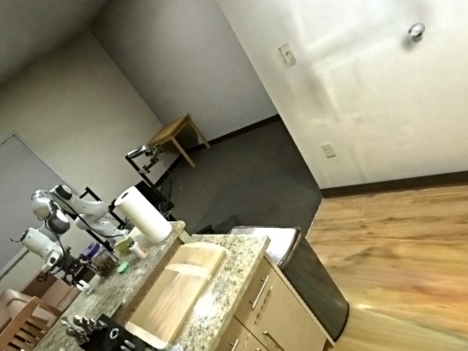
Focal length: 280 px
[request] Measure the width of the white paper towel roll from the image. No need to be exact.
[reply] around 13 centimetres
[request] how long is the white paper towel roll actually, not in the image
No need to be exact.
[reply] around 30 centimetres
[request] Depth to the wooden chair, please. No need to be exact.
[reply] around 177 centimetres
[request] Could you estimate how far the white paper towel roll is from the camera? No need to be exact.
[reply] around 133 centimetres
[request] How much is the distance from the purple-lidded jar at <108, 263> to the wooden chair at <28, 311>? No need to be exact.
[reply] around 77 centimetres
